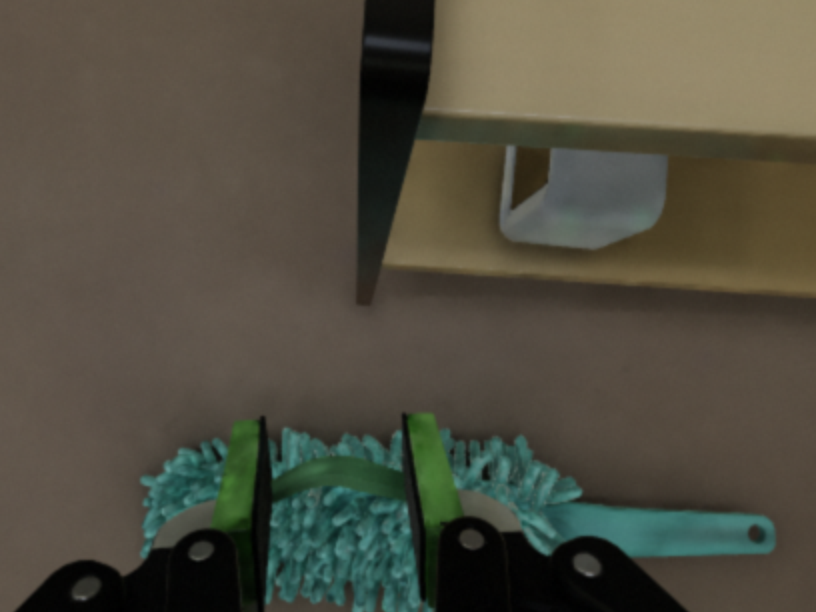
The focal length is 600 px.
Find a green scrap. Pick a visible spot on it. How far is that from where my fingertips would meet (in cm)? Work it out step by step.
Where the fingertips would meet: at (337, 450), depth: about 15.4 cm
Green scrap: at (289, 483), depth: about 15.2 cm
Forward = object depth - fingertip depth = 15.2 - 15.4 = -0.2 cm
Right of the fingertips: about -1.2 cm
Down from the fingertips: about 0.8 cm
Straight-line distance = sqrt(forward^2 + right^2 + down^2) = sqrt((-0.2)^2 + (-1.2)^2 + 0.8^2) = 1.5 cm
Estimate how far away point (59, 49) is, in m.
0.486
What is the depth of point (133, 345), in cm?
44.0
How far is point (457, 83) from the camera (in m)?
0.111
